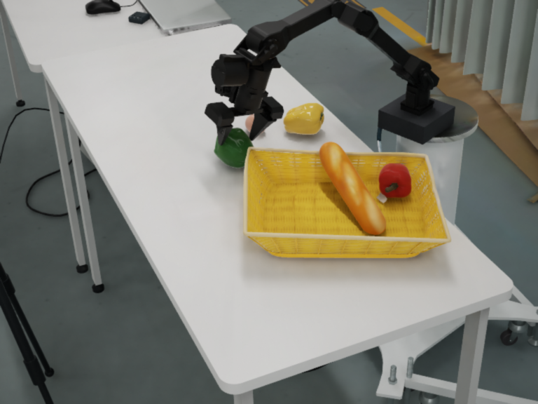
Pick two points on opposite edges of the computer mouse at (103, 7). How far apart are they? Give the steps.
Real size ≈ 11.0 cm
Endpoints: (85, 7), (120, 7)
Size in the image = 120 - 85 = 35 px
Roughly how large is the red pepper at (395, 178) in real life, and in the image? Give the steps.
Real size ≈ 7.2 cm
Endpoints: (395, 163), (395, 197)
Size in the image = 197 - 163 = 34 px
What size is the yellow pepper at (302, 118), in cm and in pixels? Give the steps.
Real size ≈ 9.7 cm
Endpoints: (283, 118), (324, 118)
Size in the image = 324 - 283 = 41 px
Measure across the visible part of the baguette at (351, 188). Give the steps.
Real size ≈ 5.3 cm
Endpoints: (341, 195), (362, 182)
Size in the image = √((362 - 341)² + (195 - 182)²) = 25 px
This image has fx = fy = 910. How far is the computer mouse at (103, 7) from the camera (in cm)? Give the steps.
Distance = focal length · real size / size in the image = 910 · 11.0 / 35 = 286.0 cm
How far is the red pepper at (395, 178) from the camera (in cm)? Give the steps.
Distance = focal length · real size / size in the image = 910 · 7.2 / 34 = 192.7 cm
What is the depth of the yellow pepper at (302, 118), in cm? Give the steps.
Distance = focal length · real size / size in the image = 910 · 9.7 / 41 = 215.3 cm
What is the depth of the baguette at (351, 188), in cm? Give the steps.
Distance = focal length · real size / size in the image = 910 · 5.3 / 25 = 192.9 cm
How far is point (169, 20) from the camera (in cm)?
280.0
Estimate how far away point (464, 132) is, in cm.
232.4
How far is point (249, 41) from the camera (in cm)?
193.9
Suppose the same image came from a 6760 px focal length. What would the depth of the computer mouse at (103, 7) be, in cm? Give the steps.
Distance = focal length · real size / size in the image = 6760 · 11.0 / 35 = 2124.6 cm
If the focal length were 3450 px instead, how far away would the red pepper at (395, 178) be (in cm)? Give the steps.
Distance = focal length · real size / size in the image = 3450 · 7.2 / 34 = 730.6 cm
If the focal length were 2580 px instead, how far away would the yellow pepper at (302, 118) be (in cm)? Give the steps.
Distance = focal length · real size / size in the image = 2580 · 9.7 / 41 = 610.4 cm
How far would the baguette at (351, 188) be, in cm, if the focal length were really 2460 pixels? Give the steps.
Distance = focal length · real size / size in the image = 2460 · 5.3 / 25 = 521.5 cm
